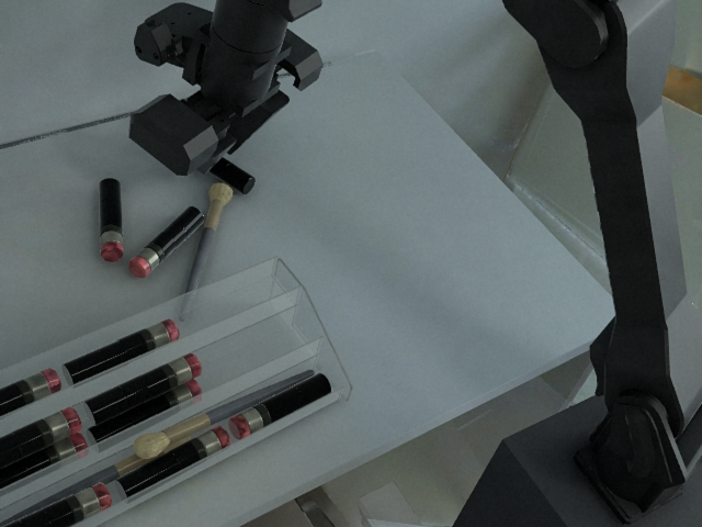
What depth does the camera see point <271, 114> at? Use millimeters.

832

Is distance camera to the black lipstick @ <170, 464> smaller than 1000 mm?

Yes

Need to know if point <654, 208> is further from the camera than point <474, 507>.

No

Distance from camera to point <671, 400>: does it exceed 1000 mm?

No

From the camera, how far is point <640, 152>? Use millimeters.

572

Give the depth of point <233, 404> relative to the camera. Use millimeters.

700

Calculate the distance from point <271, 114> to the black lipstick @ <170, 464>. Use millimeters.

320

